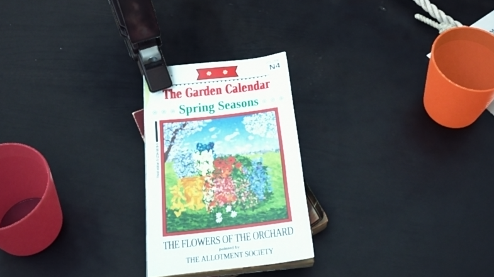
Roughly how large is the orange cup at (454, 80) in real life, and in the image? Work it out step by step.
True size ~ 9.9 cm
Opposite edges: (428, 113), (493, 34)
Size in pixels = sqrt((493 - 428)**2 + (113 - 34)**2) = 102 px
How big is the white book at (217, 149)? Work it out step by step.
True size ~ 19.3 cm
Opposite edges: (209, 62), (230, 274)
Size in pixels = sqrt((230 - 209)**2 + (274 - 62)**2) = 213 px
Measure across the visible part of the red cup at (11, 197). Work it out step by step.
True size ~ 9.2 cm
Opposite edges: (11, 143), (11, 253)
Size in pixels = 253 - 143 = 110 px
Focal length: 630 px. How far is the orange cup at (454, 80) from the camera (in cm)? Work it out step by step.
Depth = focal length * true size / size in pixels = 630 * 9.9 / 102 = 61.1 cm
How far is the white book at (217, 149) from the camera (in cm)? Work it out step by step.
Depth = focal length * true size / size in pixels = 630 * 19.3 / 213 = 57.1 cm
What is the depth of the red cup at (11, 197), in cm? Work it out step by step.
Depth = focal length * true size / size in pixels = 630 * 9.2 / 110 = 52.7 cm
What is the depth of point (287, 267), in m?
0.517
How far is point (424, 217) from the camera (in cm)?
57.6
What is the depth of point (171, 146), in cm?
54.9
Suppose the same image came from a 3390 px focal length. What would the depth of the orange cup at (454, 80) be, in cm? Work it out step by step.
Depth = focal length * true size / size in pixels = 3390 * 9.9 / 102 = 329.0 cm
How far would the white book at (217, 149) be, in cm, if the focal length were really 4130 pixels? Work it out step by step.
Depth = focal length * true size / size in pixels = 4130 * 19.3 / 213 = 374.2 cm
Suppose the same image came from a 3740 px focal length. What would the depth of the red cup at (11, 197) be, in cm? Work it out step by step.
Depth = focal length * true size / size in pixels = 3740 * 9.2 / 110 = 312.8 cm
